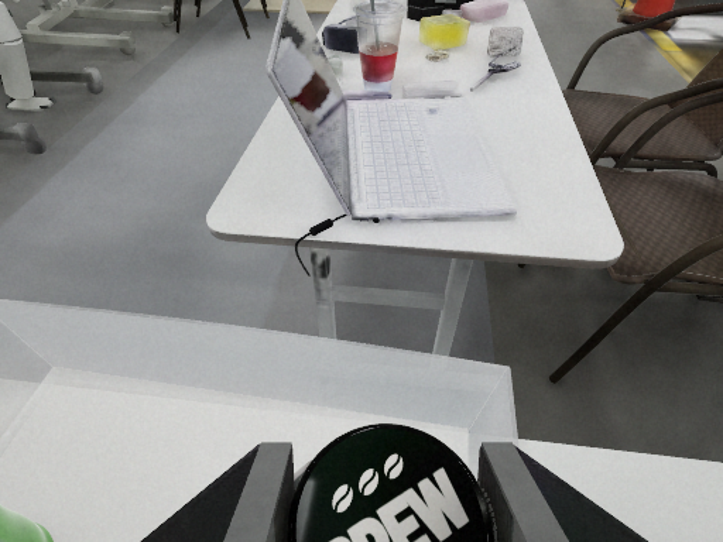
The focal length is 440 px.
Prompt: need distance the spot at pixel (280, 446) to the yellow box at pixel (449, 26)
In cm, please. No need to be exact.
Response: 118cm

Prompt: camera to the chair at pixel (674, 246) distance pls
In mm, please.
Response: 1000mm

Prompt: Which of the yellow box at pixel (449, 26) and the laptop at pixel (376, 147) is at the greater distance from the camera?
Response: the yellow box

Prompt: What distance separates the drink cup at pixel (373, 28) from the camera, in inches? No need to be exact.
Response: 32in

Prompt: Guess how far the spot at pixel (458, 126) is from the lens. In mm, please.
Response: 799mm

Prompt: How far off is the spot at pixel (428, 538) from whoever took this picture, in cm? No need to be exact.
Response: 7cm

